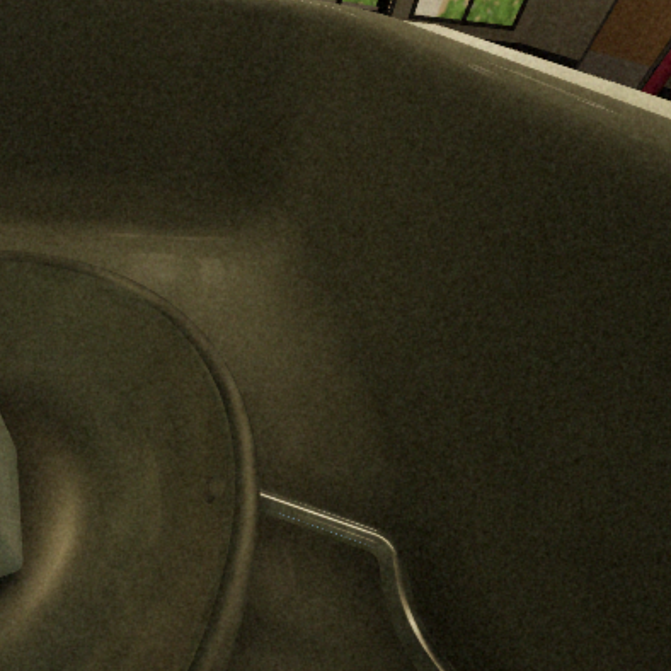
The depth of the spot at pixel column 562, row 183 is 0.06 m.
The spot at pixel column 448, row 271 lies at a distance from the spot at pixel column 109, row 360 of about 0.07 m.
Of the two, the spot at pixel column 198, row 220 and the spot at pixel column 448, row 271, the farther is the spot at pixel column 198, row 220.
